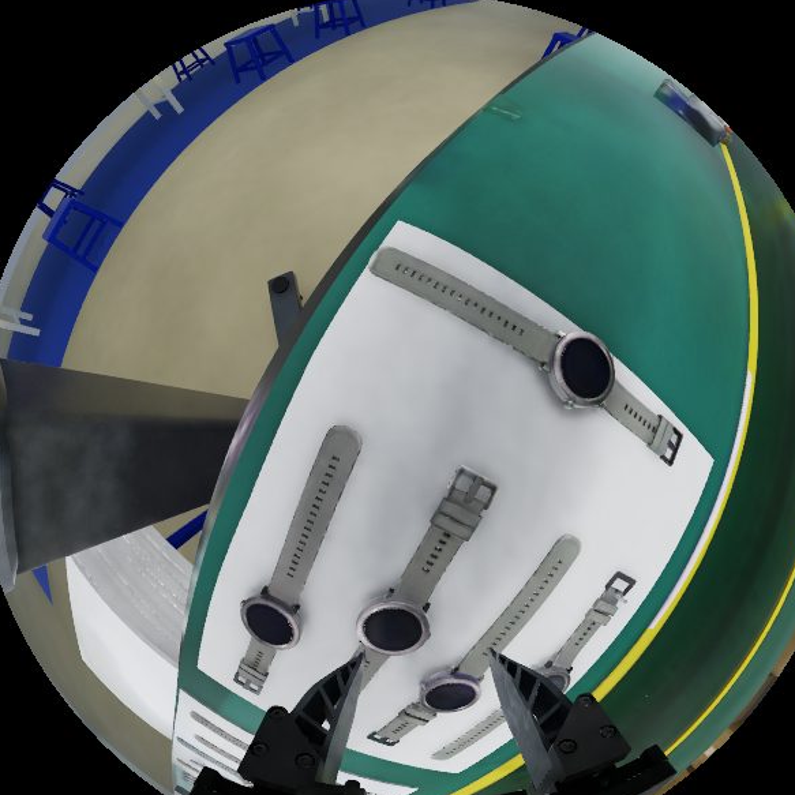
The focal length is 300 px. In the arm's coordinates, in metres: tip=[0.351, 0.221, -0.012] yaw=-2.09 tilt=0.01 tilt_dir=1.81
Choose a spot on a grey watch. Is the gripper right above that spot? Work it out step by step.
Grey watch: at (442, 698)
Spot straight below the gripper: (424, 602)
Error right in the image ≈ 0.015 m
Error up in the image ≈ -0.091 m
Image right, in the arm's axes = (cos(yaw), sin(yaw)) = (cos(-2.09), sin(-2.09)) = (-0.496, -0.868)
Image up, in the arm's axes = (-sin(yaw), cos(yaw)) = (0.868, -0.496)
Move = error right · image right + error up · image up = 0.015 · (-0.496, -0.868) + (-0.091) · (0.868, -0.496) = (-0.086, 0.032) m
New position = tip + move = (0.351, 0.221) + (-0.086, 0.032) = (0.265, 0.253) m
Length of the move = √((-0.086)² + 0.032²) = 0.092 m
Lined up (within 0.02 m)? 0.092 ≥ 0.02, so no
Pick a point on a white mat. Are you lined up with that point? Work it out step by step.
White mat: at (490, 423)
Spot straight below the gripper: (424, 602)
Error right in the image ≈ 0.037 m
Error up in the image ≈ 0.110 m
Image right, in the arm's axes = (cos(yaw), sin(yaw)) = (cos(-2.09), sin(-2.09)) = (-0.496, -0.868)
Image up, in the arm's axes = (-sin(yaw), cos(yaw)) = (0.868, -0.496)
Move = error right · image right + error up · image up = 0.037 · (-0.496, -0.868) + 0.110 · (0.868, -0.496) = (0.077, -0.087) m
New position = tip + move = (0.351, 0.221) + (0.077, -0.087) = (0.428, 0.134) m
Length of the move = √(0.077² + (-0.087)²) = 0.116 m
Lined up (within 0.02 m)? 0.116 ≥ 0.02, so no
